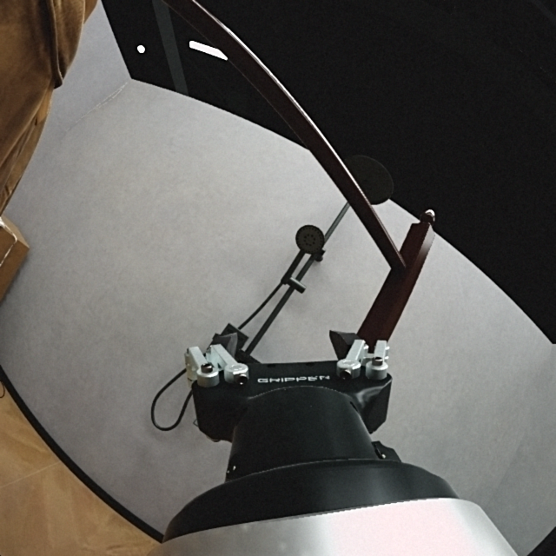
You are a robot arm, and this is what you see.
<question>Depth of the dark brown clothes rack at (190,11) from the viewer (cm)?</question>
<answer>The camera is 17.8 cm from the dark brown clothes rack at (190,11).</answer>
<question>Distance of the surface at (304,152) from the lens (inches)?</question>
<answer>The depth is 55.2 in.</answer>
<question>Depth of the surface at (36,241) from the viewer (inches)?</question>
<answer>Depth: 46.6 in.</answer>
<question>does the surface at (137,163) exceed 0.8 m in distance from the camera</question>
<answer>yes</answer>
